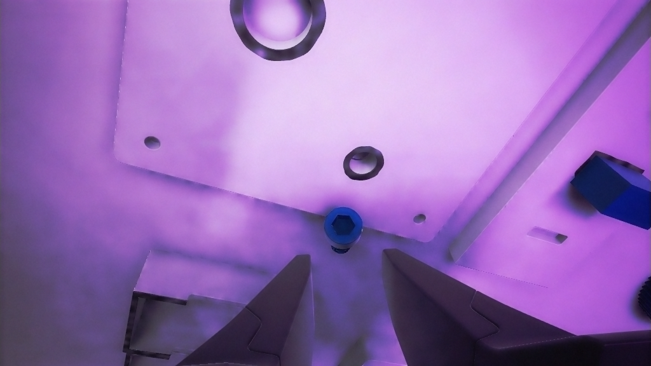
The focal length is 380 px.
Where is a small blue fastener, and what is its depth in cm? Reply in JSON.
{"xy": [341, 233], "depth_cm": 12.3}
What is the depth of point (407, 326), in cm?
8.8
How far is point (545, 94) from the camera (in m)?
0.117
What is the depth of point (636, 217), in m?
0.117
